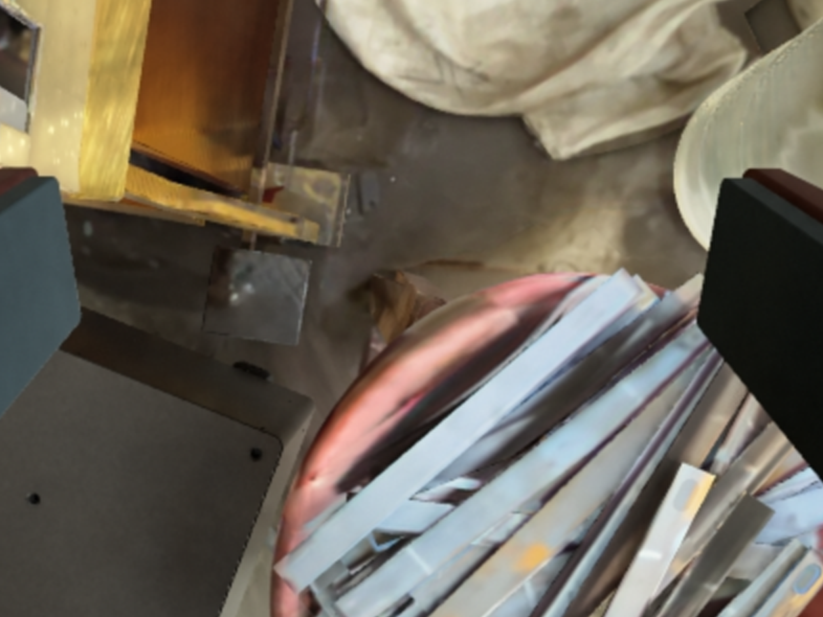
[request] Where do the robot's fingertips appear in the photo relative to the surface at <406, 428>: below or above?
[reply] Above
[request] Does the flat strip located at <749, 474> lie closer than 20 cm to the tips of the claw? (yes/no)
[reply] No
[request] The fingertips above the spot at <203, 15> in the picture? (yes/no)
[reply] No
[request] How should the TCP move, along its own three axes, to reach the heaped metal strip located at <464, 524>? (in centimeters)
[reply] Right by 4.7 cm, down by 27.9 cm, forward by 26.4 cm
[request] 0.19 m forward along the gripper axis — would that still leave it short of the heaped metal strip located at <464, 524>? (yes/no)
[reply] Yes
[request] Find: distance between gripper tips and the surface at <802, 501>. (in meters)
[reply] 0.447 m
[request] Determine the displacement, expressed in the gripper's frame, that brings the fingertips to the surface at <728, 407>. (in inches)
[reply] Right by 7.6 in, down by 8.1 in, forward by 11.0 in
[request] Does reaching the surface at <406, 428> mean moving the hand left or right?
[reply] Right
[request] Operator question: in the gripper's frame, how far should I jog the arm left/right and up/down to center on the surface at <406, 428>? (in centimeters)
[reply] Right by 1.4 cm, down by 25.4 cm
